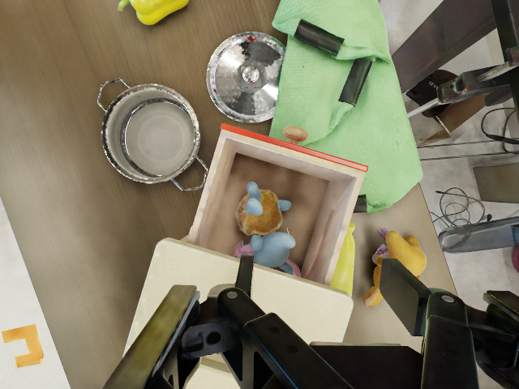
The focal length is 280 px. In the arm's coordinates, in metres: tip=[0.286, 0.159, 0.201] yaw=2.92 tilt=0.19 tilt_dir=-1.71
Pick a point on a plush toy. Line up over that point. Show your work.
Plush toy: pixel (268, 215)
Where the gripper would land: (293, 231)
Gap right in the picture ≈ -0.027 m
Gap up in the picture ≈ 0.019 m
Picture right, in the arm's axes = (cos(yaw), sin(yaw)) = (cos(2.92), sin(2.92)) = (-0.976, 0.220)
Picture up, in the arm's axes = (-sin(yaw), cos(yaw)) = (-0.220, -0.976)
Move = gap right * picture right + gap up * picture up = -0.027 * (-0.976, 0.220) + 0.019 * (-0.220, -0.976) = (0.022, -0.024) m
Goal = tip + move = (0.286, 0.159) + (0.022, -0.024) = (0.308, 0.135) m
Distance to move = sqrt(0.022^2 + (-0.024)^2) = 0.033 m
Lined up already (within 0.02 m)? 0.033 >= 0.02, so no
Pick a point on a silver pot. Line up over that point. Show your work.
Silver pot: pixel (163, 119)
Where the gripper would land: (293, 231)
Gap right in the picture ≈ -0.146 m
Gap up in the picture ≈ 0.119 m
Picture right, in the arm's axes = (cos(yaw), sin(yaw)) = (cos(2.92), sin(2.92)) = (-0.976, 0.220)
Picture up, in the arm's axes = (-sin(yaw), cos(yaw)) = (-0.220, -0.976)
Move = gap right * picture right + gap up * picture up = -0.146 * (-0.976, 0.220) + 0.119 * (-0.220, -0.976) = (0.116, -0.148) m
Goal = tip + move = (0.286, 0.159) + (0.116, -0.148) = (0.402, 0.011) m
Distance to move = sqrt(0.116^2 + (-0.148)^2) = 0.188 m
Lined up already (within 0.02 m)? 0.188 >= 0.02, so no
